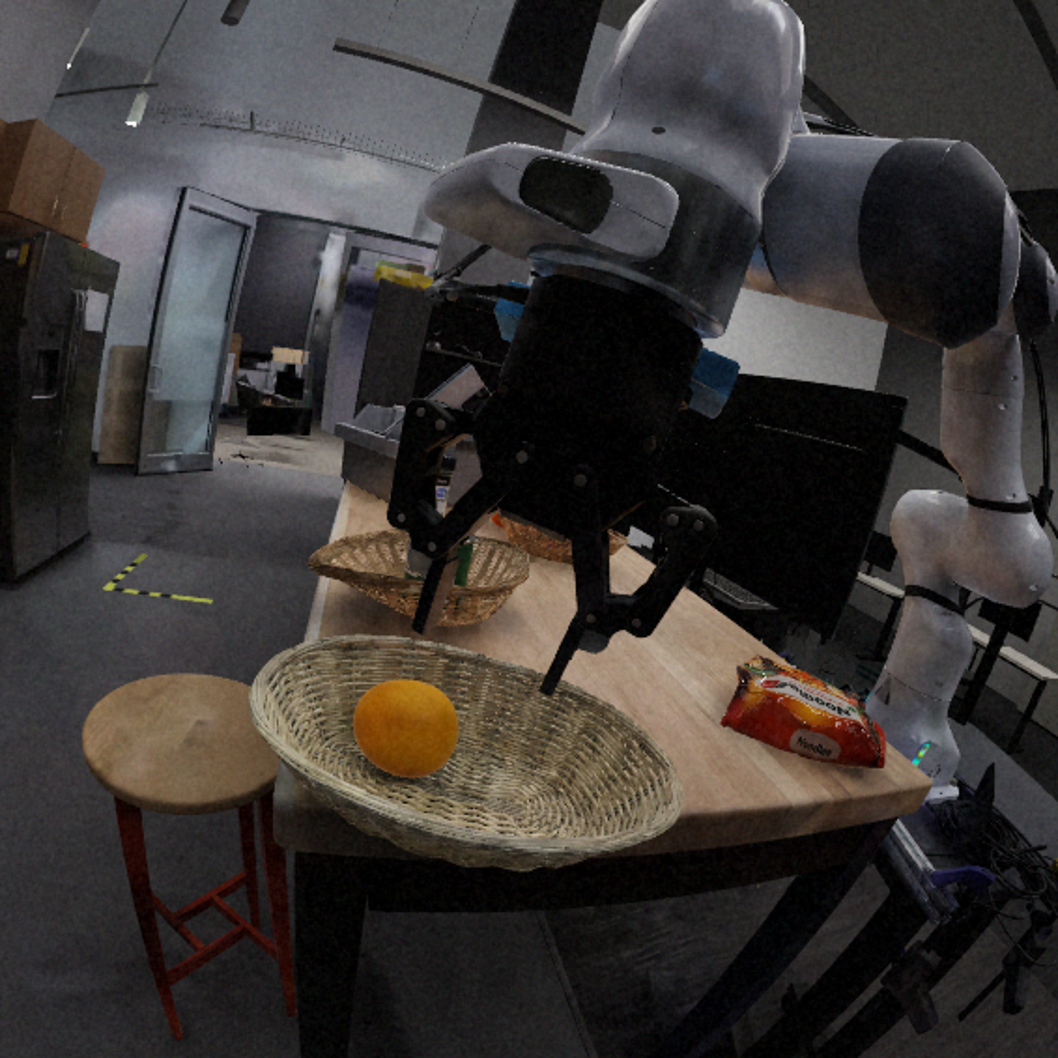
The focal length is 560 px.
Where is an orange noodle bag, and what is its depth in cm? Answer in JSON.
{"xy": [853, 735], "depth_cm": 42.4}
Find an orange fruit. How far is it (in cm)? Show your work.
Location: (419, 716)
Edge pixels: (353, 729), (457, 729)
Apparent span = 457 − 353 = 104 px
Physical span ≈ 5.6 cm
Distance = focal length × physical span ÷ apparent span = 560 × 5.6 ÷ 104 = 30.2 cm
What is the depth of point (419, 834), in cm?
22.0
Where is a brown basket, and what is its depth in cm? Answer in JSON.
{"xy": [382, 584], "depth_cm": 44.8}
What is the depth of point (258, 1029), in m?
0.860
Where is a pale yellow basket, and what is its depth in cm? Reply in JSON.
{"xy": [597, 754], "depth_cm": 33.1}
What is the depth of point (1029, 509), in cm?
43.9
